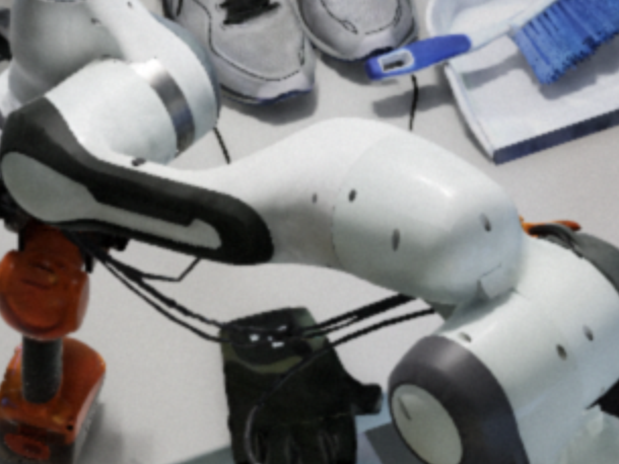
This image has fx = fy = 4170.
Give an estimate of the distance between the spot at column 364, row 227 and the spot at column 319, row 462. I need it in feet. A rough figure will do. Digits only.
2
So how far away from us is the spot at column 5, row 159 in this picture (feet)? A rough figure will do. Digits only.
10
Kindly provide the distance between the spot at column 9, row 106 and the spot at column 266, row 108. I need it in feet. A rough figure will do. Digits only.
2
